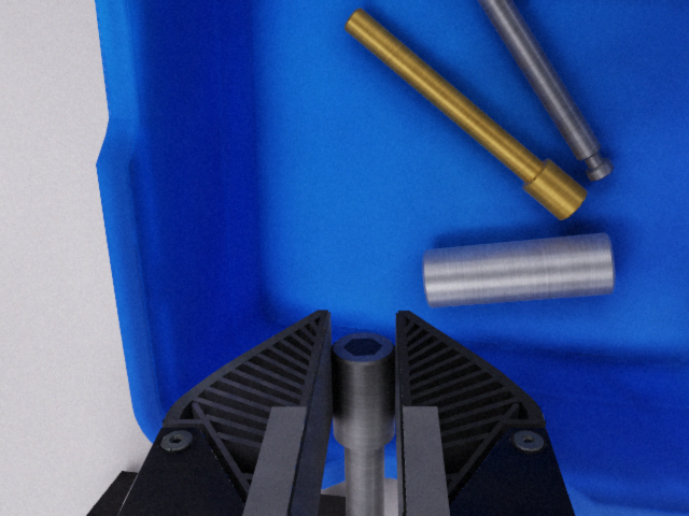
Can you estimate how wide the short metal cylinder actually is? Use cm. Just the number.

2

The short metal cylinder vs the metal bolt located at (363, 369), which is nearer the lens?

metal bolt

Compute the depth of the pin located at (403, 62) in camera coordinates. Use cm. Just the number.

24

What's your best estimate of how long the short metal cylinder is? Use cm. Just the number.

7

